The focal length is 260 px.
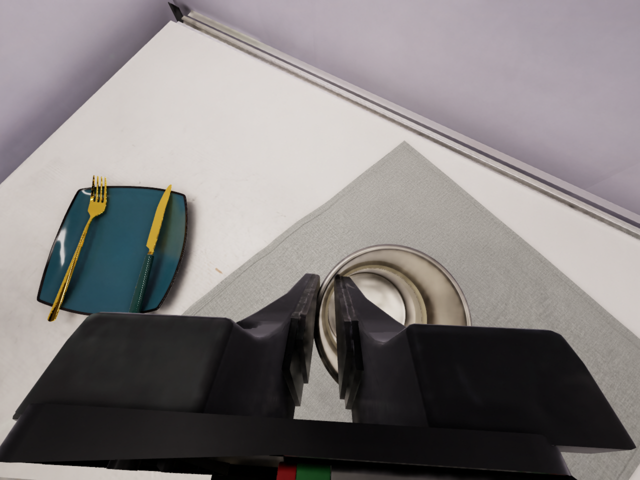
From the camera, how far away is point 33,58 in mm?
422

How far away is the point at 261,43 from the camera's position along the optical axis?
52.3cm

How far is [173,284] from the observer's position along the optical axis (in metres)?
0.38

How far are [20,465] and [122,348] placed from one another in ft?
1.67

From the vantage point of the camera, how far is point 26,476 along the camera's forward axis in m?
0.31

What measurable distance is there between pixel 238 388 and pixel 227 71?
579 millimetres

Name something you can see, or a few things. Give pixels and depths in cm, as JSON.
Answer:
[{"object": "gold fork", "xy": [95, 208], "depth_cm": 39.4}, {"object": "green-handled gold knife", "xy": [143, 273], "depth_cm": 34.9}]

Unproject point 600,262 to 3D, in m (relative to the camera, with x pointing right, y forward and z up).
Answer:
(0.399, 0.374, -0.032)

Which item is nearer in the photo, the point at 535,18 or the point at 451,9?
the point at 535,18

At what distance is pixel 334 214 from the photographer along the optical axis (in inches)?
15.79

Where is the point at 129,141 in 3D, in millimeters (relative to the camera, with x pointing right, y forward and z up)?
(-324, 446, 168)

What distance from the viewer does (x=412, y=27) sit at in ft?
1.16

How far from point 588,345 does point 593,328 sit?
24 millimetres

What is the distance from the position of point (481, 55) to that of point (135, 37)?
636 mm

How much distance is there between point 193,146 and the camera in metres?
0.44

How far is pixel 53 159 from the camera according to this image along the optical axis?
1.438ft

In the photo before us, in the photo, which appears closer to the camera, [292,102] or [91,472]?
[91,472]

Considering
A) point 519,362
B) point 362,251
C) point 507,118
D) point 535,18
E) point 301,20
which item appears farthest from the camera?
point 301,20
